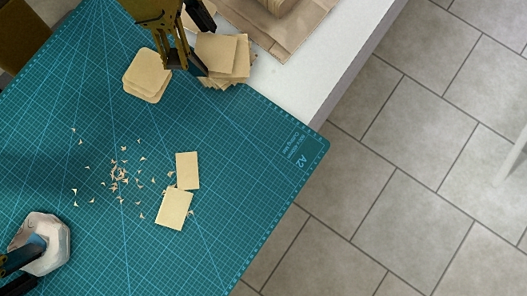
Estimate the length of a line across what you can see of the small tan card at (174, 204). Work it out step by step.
True size ≈ 5.5 cm
Edge pixels: (167, 227), (180, 189)
Size in the image = √((180 − 167)² + (227 − 189)²) = 40 px
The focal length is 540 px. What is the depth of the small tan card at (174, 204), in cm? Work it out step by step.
Depth = focal length × true size ÷ size in the image = 540 × 5.5 ÷ 40 = 74.2 cm
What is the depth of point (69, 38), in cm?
84.4
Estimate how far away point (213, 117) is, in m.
0.808
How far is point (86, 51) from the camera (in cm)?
83.8
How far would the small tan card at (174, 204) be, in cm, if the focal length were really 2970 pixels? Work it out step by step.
Depth = focal length × true size ÷ size in the image = 2970 × 5.5 ÷ 40 = 408.4 cm
